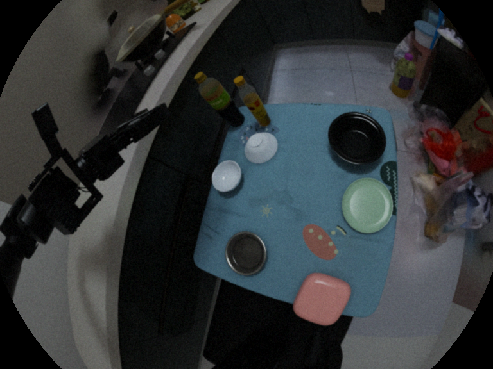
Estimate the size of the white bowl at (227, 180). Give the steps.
Physical span ≈ 9.8 cm
Opposite edges: (215, 187), (238, 164)
Span in the image = √((238 − 215)² + (187 − 164)²) = 33 px
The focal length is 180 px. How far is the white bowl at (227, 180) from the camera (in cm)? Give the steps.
Depth = focal length × physical span / span in the image = 180 × 9.8 / 33 = 53.5 cm
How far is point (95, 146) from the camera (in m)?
0.182
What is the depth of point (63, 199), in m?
0.162
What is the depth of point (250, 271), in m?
0.436
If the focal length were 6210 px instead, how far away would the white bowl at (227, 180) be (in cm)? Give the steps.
Depth = focal length × physical span / span in the image = 6210 × 9.8 / 33 = 1844.2 cm
